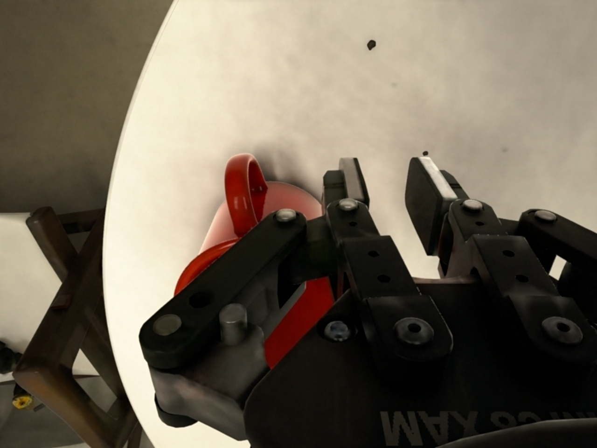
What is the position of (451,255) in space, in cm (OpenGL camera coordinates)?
(4.4, -0.9, -12.3)

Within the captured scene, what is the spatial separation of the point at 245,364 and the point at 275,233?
39 millimetres

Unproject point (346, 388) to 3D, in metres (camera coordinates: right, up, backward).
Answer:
(0.008, -0.029, -0.075)

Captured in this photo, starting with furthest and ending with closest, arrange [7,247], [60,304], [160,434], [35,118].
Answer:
[35,118] > [7,247] > [60,304] > [160,434]

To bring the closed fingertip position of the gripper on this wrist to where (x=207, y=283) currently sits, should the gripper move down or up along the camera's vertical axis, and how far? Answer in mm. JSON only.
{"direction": "down", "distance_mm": 31}

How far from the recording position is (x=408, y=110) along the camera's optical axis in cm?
24.9

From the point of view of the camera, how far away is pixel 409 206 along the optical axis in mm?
168

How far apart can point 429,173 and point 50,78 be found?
1.042 metres

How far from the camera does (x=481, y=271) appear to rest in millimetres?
99

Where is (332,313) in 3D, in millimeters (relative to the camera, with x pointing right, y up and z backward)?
(7, -19, -91)

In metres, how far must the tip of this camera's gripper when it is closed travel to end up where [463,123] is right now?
0.112

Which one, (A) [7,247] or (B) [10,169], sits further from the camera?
(B) [10,169]

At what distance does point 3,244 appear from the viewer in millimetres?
676

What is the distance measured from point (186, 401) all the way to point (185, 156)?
7.79 inches

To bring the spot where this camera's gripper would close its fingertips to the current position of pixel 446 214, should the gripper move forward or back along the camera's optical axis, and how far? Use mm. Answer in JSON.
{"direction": "back", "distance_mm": 39}

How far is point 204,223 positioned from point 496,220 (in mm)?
204

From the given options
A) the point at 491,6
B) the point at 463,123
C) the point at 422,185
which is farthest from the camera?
the point at 463,123

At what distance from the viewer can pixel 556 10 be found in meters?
0.223

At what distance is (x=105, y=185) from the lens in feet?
3.536

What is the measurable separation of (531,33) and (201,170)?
0.200 metres

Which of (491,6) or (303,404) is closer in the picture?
(303,404)

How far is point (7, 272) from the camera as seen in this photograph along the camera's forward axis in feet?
2.350

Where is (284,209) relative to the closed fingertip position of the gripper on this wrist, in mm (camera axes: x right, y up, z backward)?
(-36, -13, 49)

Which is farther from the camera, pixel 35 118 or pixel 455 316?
pixel 35 118

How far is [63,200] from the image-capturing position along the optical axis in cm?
109.9

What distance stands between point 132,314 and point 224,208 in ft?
0.433

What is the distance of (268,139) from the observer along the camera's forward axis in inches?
10.17
